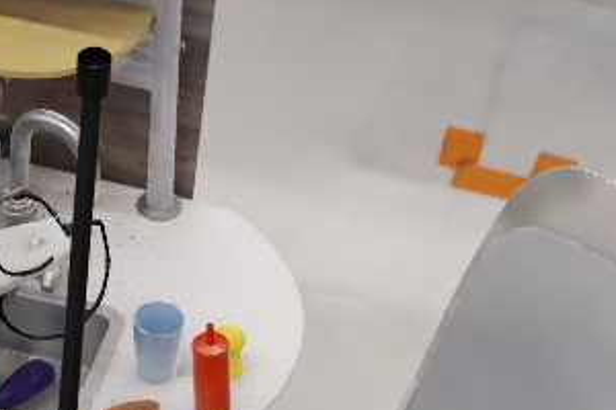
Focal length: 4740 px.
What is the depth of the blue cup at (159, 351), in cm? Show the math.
Actual span ≈ 7.6 cm
Endpoints: (159, 301), (159, 382)
Span in the image = 382 − 301 = 81 px
Depth = focal length × actual span / span in the image = 4740 × 7.6 / 81 = 444.7 cm
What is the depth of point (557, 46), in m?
5.696
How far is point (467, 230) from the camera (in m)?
5.433
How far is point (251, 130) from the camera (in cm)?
555.7
